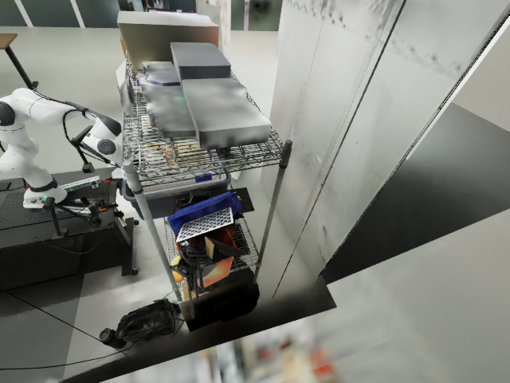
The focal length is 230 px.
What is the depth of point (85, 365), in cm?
151.1
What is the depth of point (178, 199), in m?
1.406
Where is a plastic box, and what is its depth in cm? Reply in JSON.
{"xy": [213, 178], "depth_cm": 142.4}
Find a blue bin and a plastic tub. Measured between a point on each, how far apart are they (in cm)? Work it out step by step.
Blue bin: pixel (205, 210), depth ≈ 127.9 cm
Plastic tub: pixel (221, 176), depth ≈ 156.2 cm
Gap in the image plane ≈ 21.3 cm
Depth gap = 156.2 - 127.9 = 28.3 cm
Distance = √(gap in the image plane² + depth gap²) = √(21.3² + 28.3²) = 35.4 cm
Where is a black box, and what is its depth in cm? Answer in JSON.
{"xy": [223, 251], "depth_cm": 107.3}
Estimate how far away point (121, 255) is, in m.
1.953
